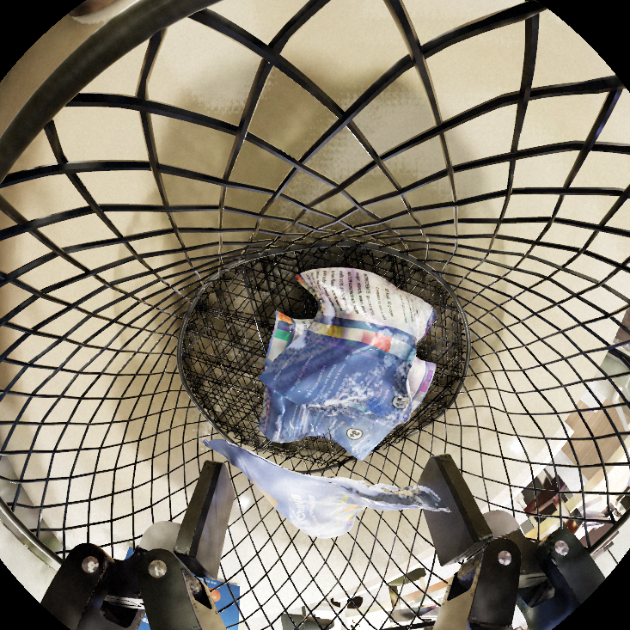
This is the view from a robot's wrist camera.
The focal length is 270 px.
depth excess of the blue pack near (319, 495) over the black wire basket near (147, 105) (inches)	1.8
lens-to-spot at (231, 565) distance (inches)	8.5
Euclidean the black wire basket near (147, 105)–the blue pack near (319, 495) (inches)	3.3
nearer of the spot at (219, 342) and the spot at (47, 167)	spot at (47, 167)
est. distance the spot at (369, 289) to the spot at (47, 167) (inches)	3.7
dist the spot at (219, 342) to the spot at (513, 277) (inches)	6.1
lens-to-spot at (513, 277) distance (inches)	4.6
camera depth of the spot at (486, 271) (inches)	4.5
